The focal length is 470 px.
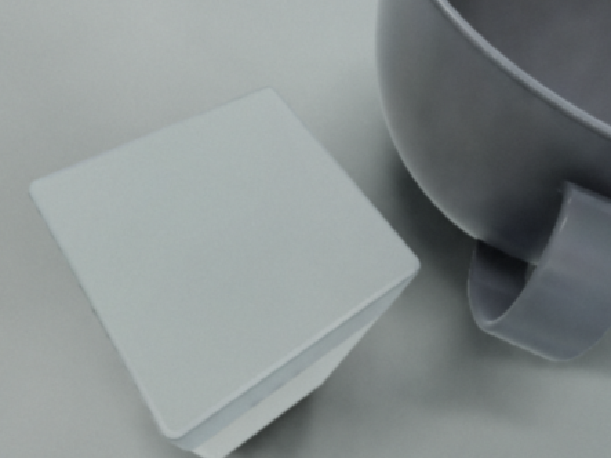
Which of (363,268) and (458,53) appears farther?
(458,53)

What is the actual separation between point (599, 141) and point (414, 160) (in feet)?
0.258

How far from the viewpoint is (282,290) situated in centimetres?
9.0

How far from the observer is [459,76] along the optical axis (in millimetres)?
133

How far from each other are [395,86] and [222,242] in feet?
0.353

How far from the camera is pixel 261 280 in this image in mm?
90

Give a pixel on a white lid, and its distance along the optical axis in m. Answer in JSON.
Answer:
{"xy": [255, 291], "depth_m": 0.089}

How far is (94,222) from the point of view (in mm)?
92

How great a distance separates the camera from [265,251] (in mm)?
93

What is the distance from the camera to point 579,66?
27.3cm

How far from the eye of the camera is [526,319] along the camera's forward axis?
0.125 meters

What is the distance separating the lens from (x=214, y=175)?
0.100 meters

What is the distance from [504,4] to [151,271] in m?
0.265

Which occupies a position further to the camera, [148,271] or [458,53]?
[458,53]

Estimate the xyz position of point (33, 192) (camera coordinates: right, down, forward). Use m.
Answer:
(-0.052, -0.007, 0.093)

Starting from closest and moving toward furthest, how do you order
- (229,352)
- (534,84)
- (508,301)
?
(229,352), (534,84), (508,301)

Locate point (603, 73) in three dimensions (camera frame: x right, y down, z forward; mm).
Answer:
(174, -91, 268)

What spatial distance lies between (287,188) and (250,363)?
0.037 meters
